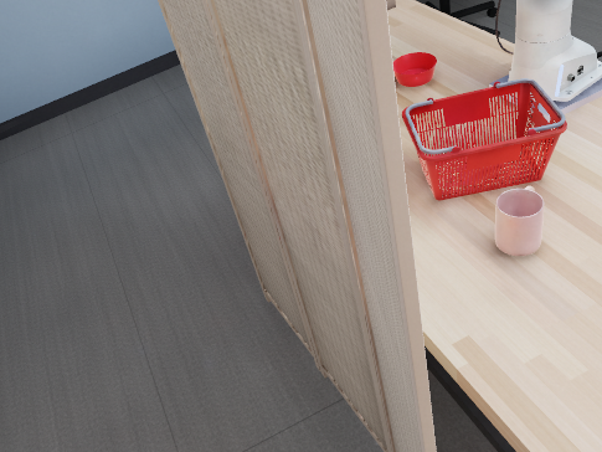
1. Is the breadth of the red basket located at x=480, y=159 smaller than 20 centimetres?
No.
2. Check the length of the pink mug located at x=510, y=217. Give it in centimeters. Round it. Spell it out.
Twelve centimetres.
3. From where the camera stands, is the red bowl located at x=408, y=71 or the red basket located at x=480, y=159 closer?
The red basket.
